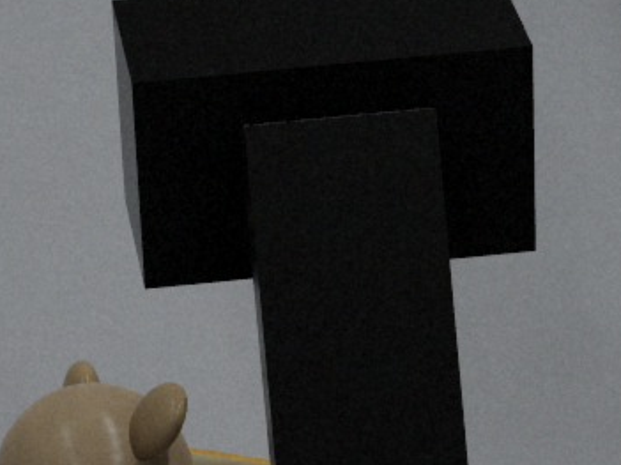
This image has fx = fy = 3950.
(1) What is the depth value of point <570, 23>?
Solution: around 73.1 centimeters
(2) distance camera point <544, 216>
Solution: around 68.9 centimeters
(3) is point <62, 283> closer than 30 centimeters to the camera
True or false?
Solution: false
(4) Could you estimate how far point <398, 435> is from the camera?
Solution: around 40.9 centimeters
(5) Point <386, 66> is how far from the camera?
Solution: around 40.9 centimeters
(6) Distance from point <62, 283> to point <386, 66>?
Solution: around 27.1 centimeters
